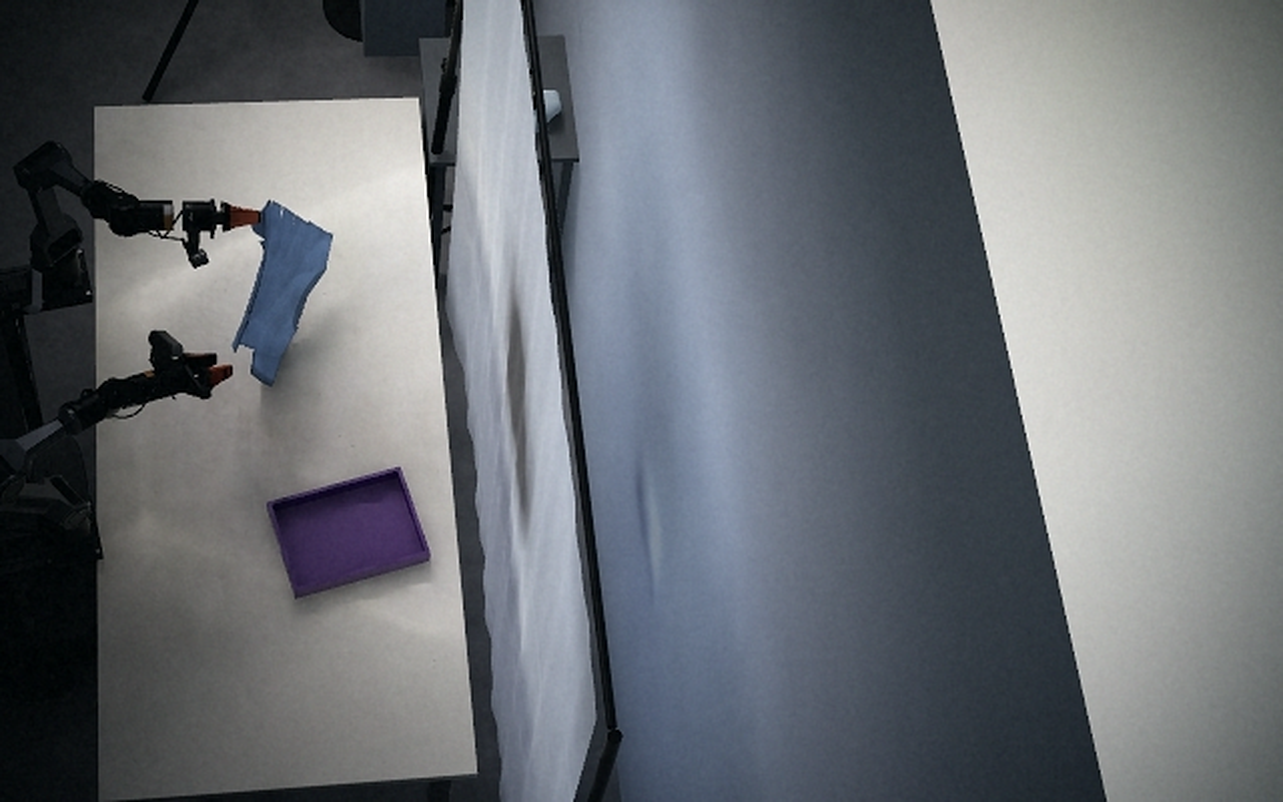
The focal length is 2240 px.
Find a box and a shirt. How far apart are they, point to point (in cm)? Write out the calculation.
Box: pixel (349, 548), depth ≈ 447.2 cm
Shirt: pixel (279, 313), depth ≈ 458.4 cm
Gap in the image plane ≈ 49.9 cm
Depth gap = 458.4 - 447.2 = 11.2 cm
Straight-line distance = √(gap in the image plane² + depth gap²) = √(49.9² + 11.2²) = 51.1 cm
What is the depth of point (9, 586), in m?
4.594
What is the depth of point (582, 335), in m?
5.339
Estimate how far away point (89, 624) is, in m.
4.923
